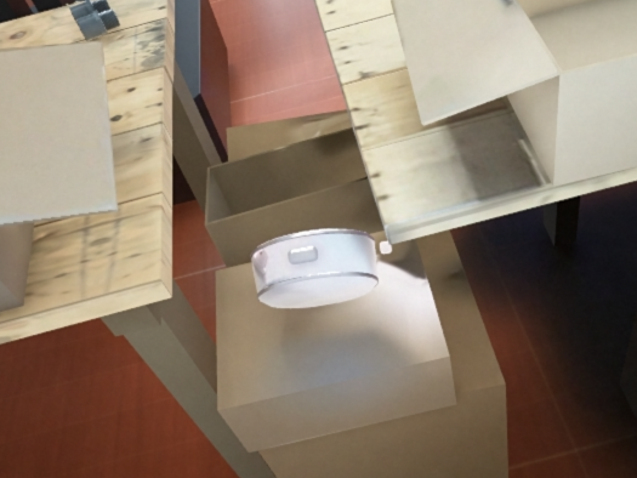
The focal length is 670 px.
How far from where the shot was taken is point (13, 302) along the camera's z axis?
536 millimetres

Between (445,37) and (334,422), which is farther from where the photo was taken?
(334,422)

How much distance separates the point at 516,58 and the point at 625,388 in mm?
705

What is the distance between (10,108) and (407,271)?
0.36m

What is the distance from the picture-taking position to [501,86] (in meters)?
0.45

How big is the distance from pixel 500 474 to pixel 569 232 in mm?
529

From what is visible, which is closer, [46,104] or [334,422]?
[46,104]

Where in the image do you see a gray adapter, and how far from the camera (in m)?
(92, 28), 0.781 m

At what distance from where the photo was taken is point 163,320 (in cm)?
59.8

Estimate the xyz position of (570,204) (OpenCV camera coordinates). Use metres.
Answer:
(0.429, -0.059, 1.113)

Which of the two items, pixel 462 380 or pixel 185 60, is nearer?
pixel 462 380

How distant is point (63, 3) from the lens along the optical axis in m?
1.36

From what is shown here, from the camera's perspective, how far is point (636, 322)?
0.87m

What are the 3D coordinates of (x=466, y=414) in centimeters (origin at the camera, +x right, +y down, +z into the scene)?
(14.9, 17.6, 66.7)

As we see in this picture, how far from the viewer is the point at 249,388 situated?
58.8 cm

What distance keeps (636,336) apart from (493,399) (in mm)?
346

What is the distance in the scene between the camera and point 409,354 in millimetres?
573

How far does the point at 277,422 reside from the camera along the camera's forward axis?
61.1cm
